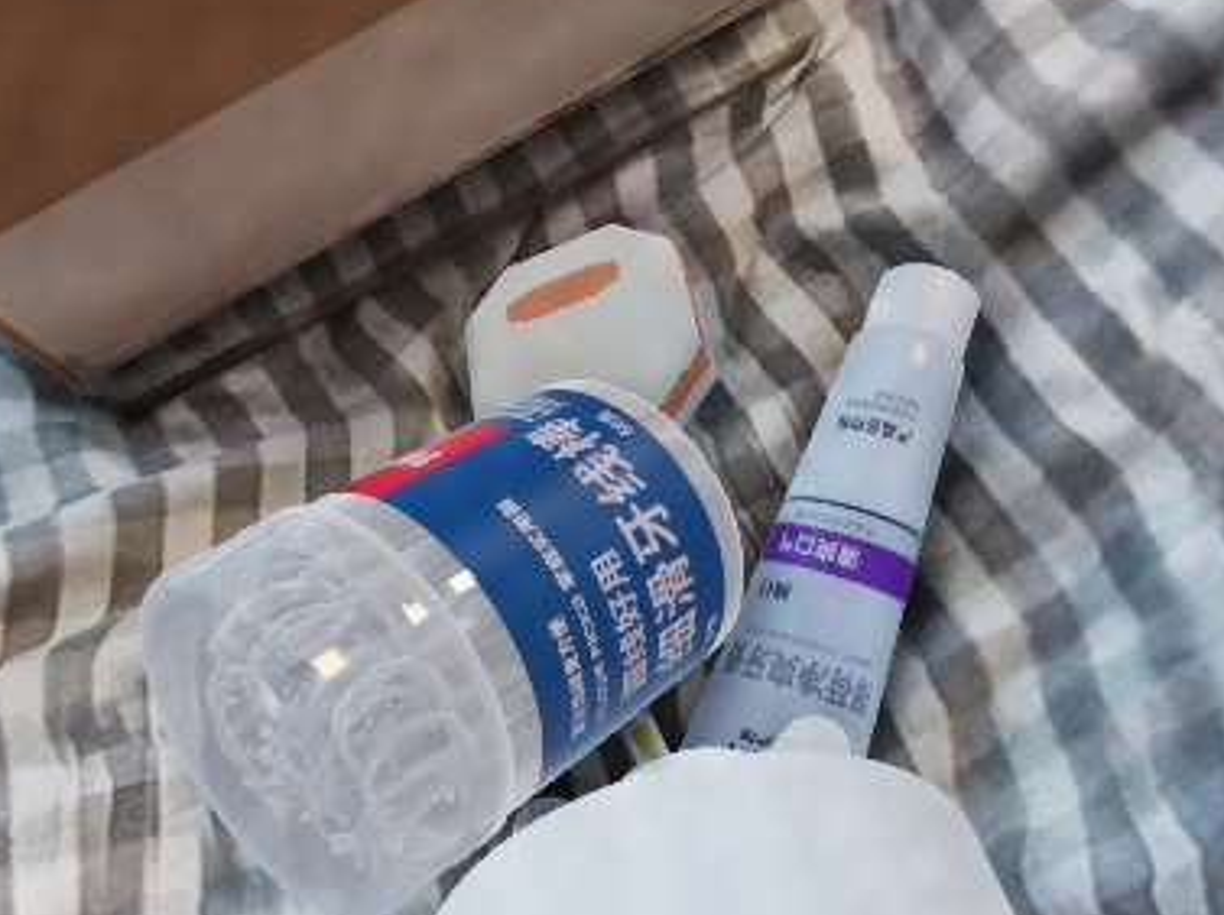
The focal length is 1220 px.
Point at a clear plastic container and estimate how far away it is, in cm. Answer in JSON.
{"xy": [605, 527], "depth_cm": 20.0}
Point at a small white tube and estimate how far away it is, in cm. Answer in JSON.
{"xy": [836, 536], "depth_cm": 22.7}
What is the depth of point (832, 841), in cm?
14.9
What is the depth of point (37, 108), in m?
0.208
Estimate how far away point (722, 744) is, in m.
0.224
